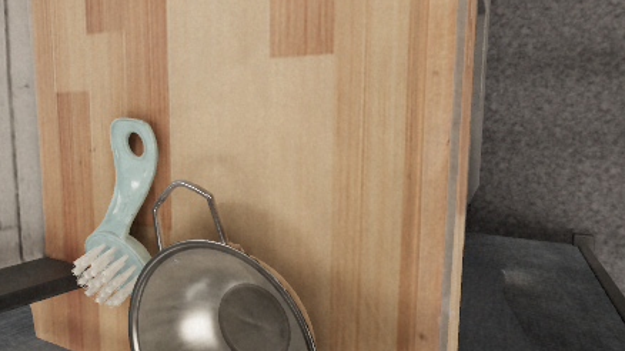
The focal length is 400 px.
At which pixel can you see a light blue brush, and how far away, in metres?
(131, 186), 0.216 metres

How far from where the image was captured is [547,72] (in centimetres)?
63.5

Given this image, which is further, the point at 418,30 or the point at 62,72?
the point at 62,72

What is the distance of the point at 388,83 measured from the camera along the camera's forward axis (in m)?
0.153

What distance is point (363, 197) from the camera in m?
0.162

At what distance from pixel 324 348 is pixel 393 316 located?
0.038 m

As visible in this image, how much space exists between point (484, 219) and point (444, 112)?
2.039ft

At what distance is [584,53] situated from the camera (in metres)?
0.611

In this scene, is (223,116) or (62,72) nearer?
(223,116)

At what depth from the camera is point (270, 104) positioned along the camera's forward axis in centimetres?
17.8

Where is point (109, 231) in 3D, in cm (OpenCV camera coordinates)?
(-10.3, 2.9, 20.4)

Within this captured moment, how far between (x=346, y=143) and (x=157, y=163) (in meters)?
0.107

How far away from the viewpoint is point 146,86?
21.0cm

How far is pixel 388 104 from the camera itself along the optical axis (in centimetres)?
15.4

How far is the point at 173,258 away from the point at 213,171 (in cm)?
4.5

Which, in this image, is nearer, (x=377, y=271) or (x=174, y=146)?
(x=377, y=271)

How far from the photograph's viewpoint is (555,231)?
65.2 centimetres

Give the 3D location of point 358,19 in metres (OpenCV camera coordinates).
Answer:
(0.018, -0.062, 0.156)
